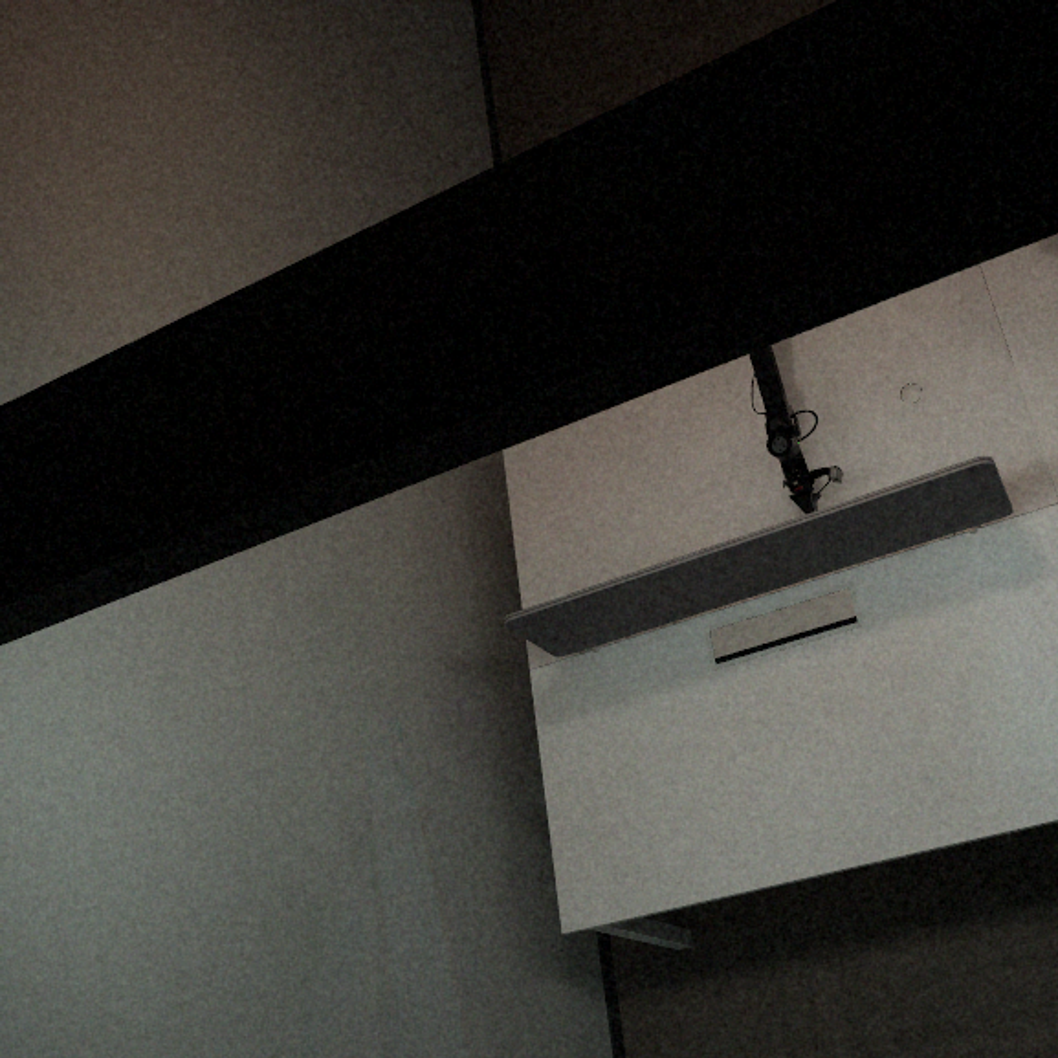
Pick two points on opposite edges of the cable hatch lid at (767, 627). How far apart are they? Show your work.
Real size ~ 36.4 cm
Endpoints: (713, 644), (852, 602)
Apparent size = sqrt((852 - 713)**2 + (644 - 602)**2) = 145 px
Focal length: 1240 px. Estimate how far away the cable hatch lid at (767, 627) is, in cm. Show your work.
Distance = focal length * real size / apparent size = 1240 * 36.4 / 145 = 311.3 cm
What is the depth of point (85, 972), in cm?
200.6
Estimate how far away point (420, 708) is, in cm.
322.1
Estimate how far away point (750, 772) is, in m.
2.986
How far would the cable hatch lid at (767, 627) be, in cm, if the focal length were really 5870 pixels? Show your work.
Distance = focal length * real size / apparent size = 5870 * 36.4 / 145 = 1473.6 cm
